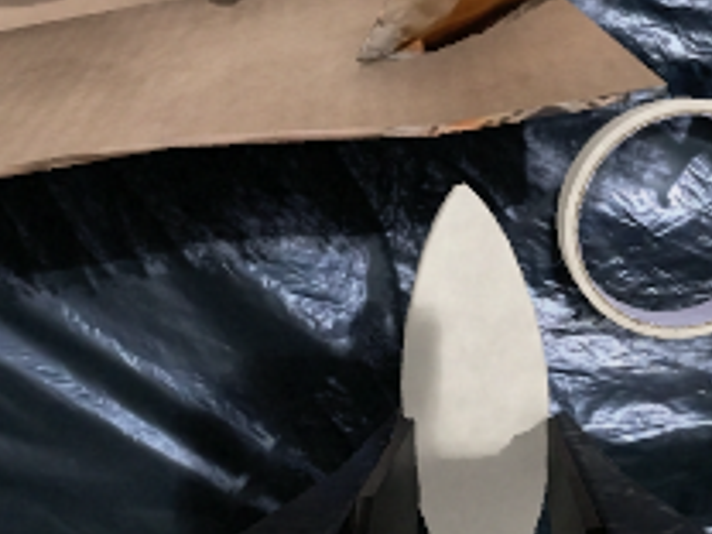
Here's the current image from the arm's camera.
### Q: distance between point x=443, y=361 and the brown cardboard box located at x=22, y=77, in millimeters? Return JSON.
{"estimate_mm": 167}

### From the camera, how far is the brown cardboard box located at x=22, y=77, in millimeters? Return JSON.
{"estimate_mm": 223}

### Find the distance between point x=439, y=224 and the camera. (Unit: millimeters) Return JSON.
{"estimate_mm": 124}

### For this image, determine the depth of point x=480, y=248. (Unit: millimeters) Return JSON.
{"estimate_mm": 126}

